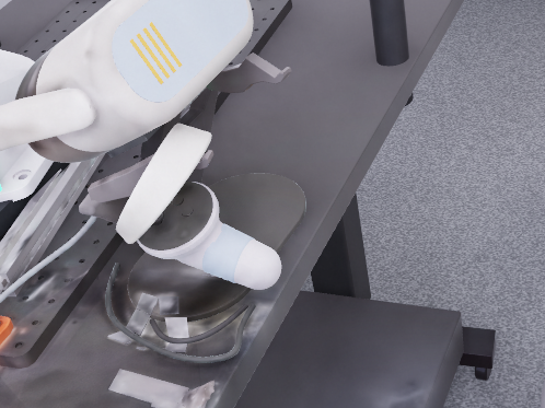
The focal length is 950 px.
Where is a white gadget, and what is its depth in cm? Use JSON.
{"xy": [201, 24], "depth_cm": 65.1}
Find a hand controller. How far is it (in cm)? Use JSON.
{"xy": [228, 253], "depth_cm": 67.4}
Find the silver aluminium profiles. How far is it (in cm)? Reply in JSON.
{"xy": [66, 188], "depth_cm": 83.5}
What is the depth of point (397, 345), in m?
1.57
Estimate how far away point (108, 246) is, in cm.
79.6
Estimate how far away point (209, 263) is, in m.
0.68
